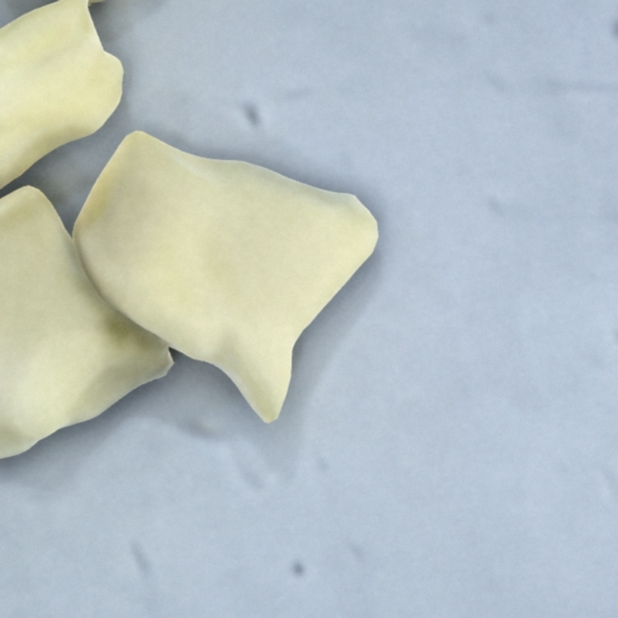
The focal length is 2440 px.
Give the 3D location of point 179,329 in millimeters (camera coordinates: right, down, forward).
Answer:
(-31, 5, 579)

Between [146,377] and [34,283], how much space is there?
0.037m

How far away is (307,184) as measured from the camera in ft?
2.040

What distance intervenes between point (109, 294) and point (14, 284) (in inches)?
0.99

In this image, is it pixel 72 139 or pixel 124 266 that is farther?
pixel 72 139

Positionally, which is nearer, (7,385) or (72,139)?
(7,385)

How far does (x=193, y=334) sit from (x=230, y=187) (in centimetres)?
4.3

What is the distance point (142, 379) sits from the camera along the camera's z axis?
604 mm

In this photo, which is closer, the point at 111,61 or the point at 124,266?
the point at 124,266

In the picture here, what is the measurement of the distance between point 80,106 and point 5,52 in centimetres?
2.5

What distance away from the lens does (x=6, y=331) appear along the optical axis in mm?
588

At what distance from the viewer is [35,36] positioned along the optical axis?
60.3cm

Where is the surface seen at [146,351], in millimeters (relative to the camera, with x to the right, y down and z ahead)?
(-40, 10, 593)

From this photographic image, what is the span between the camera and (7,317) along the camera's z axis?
590 mm

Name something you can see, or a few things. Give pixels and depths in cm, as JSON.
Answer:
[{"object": "dough chunk", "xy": [218, 264], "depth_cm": 58.7}]

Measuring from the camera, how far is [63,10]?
60.7 centimetres

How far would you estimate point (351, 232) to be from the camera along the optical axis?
2.001 ft

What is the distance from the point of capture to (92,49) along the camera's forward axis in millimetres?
613
